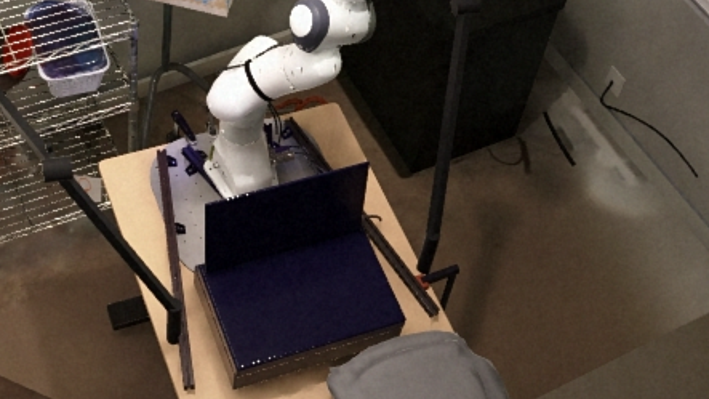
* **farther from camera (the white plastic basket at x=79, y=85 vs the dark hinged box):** the white plastic basket
